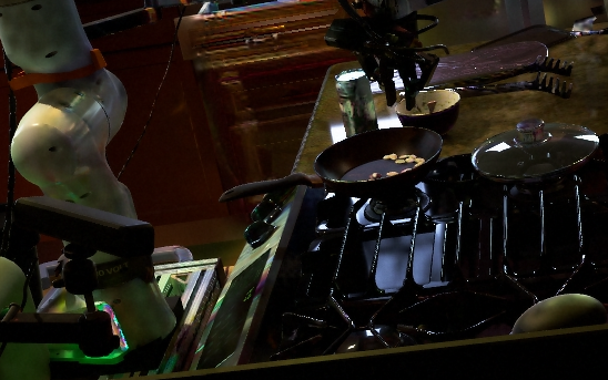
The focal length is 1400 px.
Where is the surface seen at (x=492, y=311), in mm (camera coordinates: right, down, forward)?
(244, 158, 1813)

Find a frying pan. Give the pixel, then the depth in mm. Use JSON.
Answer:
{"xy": [333, 163], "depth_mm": 2191}

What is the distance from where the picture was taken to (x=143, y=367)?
2.001m

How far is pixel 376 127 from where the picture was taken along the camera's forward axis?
7.710 ft

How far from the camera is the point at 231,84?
412.6 centimetres

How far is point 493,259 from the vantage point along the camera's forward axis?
1945mm

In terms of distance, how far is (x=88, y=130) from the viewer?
1871mm

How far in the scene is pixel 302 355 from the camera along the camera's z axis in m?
1.818

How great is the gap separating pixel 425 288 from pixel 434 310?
0.031m

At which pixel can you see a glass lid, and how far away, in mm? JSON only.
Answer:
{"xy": [533, 153], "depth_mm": 2043}

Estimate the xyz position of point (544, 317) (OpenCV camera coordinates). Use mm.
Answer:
(208, 110, 1208)

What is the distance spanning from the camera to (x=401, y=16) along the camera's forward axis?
2.036 meters

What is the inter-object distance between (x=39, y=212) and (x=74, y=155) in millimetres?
483

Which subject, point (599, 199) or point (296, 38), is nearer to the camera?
point (599, 199)

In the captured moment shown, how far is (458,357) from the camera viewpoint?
119.1 cm

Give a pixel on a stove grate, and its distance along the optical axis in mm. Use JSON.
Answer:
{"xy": [463, 221], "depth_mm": 2014}

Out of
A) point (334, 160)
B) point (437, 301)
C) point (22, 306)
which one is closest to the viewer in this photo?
point (22, 306)

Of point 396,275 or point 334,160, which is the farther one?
point 334,160

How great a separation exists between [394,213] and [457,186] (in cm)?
11.2

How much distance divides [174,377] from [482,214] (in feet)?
2.875
